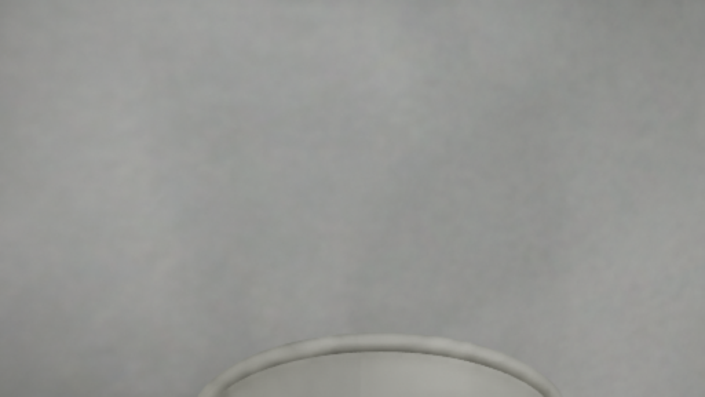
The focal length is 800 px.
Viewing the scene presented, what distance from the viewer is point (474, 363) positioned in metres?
0.143

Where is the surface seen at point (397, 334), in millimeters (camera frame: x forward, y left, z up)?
(140, -8, -24)

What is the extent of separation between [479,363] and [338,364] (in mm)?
25

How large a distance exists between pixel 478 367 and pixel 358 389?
2.2 centimetres

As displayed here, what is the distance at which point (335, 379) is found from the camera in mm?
139

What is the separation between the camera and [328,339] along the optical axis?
0.463ft

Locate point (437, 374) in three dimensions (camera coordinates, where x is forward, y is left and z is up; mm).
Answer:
(140, -15, -31)

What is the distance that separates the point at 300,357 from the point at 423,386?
0.022m

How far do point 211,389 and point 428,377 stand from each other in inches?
1.69

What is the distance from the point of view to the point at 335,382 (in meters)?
0.139

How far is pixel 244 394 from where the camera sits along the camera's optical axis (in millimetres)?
147

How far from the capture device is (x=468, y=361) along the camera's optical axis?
0.143 m

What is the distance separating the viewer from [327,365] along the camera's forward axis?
5.55 inches

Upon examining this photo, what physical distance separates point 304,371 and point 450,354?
0.085 feet

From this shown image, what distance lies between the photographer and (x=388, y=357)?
14.0cm

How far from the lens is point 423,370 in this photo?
14.0 cm

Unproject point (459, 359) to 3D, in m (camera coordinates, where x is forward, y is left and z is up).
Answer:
(0.142, -0.019, -0.028)
